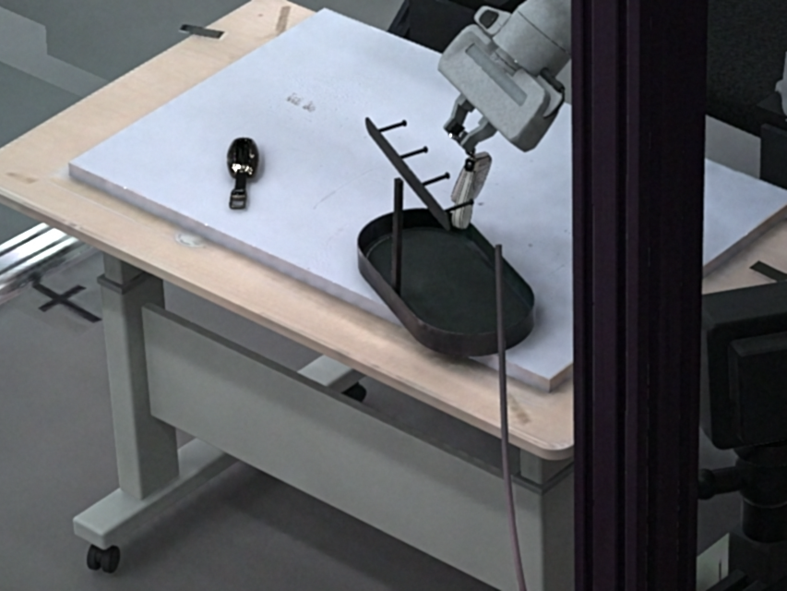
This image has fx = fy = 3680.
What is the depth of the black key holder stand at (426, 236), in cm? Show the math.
Physical span ≈ 15.5 cm
Edges: (357, 239), (482, 235)
Span in pixels = √((482 − 357)² + (239 − 235)²) = 125 px
Distance from the camera = focal length × physical span ÷ span in pixels = 3680 × 15.5 ÷ 125 = 456.3 cm
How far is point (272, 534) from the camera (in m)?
5.139
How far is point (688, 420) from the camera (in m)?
3.242
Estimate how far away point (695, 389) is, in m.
3.228
